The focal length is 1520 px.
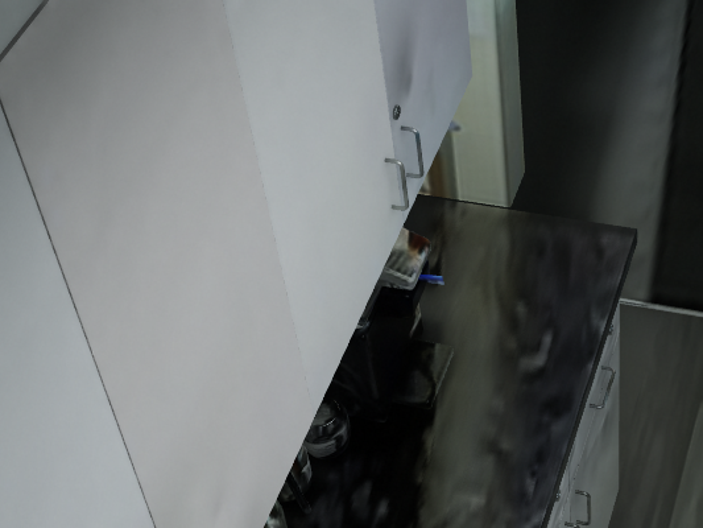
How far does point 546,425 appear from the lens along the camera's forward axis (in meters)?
2.801

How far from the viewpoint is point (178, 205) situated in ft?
5.670

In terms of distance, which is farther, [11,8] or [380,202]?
[380,202]

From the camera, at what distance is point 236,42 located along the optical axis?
5.931 feet

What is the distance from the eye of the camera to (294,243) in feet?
6.872

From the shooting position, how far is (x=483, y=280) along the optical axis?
3083 millimetres

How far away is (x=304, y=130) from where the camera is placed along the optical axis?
2059 mm

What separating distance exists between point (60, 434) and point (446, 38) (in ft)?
4.253

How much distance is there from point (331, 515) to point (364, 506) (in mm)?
61

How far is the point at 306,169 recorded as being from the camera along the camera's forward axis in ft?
6.865

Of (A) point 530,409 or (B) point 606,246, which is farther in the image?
(B) point 606,246

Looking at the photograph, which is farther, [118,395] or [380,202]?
[380,202]

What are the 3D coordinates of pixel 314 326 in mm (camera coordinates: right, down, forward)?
(-54, 92, 2224)

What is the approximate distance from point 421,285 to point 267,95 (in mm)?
911

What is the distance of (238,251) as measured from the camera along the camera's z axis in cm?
191.1

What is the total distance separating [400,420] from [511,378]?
0.229 metres

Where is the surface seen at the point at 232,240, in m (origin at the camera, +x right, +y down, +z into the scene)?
(-0.148, -0.029, 1.890)
